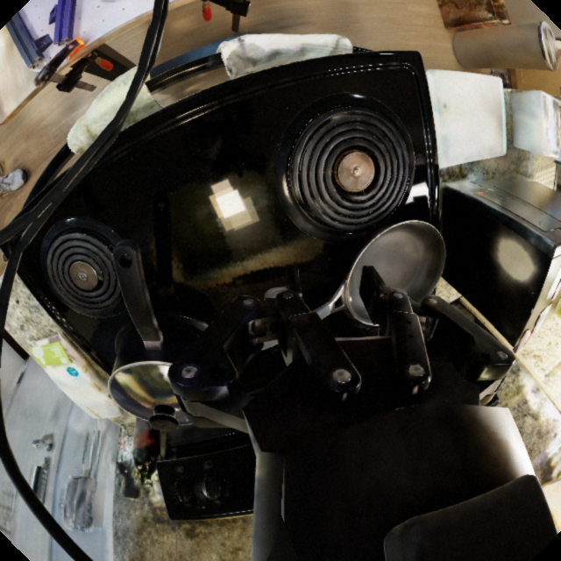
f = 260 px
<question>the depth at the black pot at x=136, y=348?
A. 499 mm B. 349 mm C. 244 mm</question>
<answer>B</answer>
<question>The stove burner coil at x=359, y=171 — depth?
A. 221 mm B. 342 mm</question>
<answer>B</answer>
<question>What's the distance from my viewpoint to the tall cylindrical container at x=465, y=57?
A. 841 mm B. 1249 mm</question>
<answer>A</answer>
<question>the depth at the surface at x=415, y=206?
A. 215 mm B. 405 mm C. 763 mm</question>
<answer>B</answer>
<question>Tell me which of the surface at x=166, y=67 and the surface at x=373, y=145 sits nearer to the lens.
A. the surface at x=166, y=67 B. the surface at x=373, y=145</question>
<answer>B</answer>
